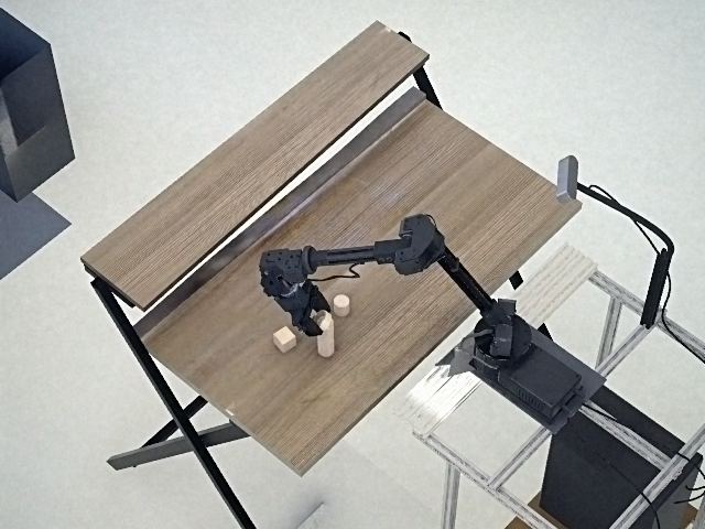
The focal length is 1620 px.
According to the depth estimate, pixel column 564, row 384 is 2.83 m from the camera.
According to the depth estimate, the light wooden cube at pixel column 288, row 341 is 2.93 m from the camera.
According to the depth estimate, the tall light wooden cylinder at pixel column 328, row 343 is 2.90 m from the camera.
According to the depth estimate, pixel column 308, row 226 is 3.12 m from the camera.
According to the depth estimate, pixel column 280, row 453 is 2.82 m from the camera.
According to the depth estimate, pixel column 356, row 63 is 3.18 m from the camera.
